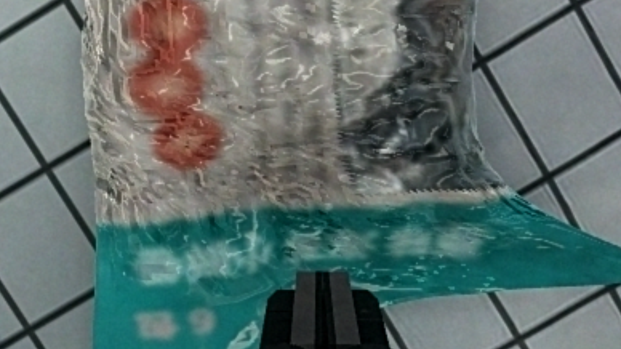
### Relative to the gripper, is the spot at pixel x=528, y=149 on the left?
no

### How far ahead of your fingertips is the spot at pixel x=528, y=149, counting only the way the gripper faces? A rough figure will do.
7 centimetres along the approach axis.

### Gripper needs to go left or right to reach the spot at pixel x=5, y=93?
I'm going with left.

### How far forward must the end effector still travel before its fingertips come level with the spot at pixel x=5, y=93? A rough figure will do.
8 centimetres.

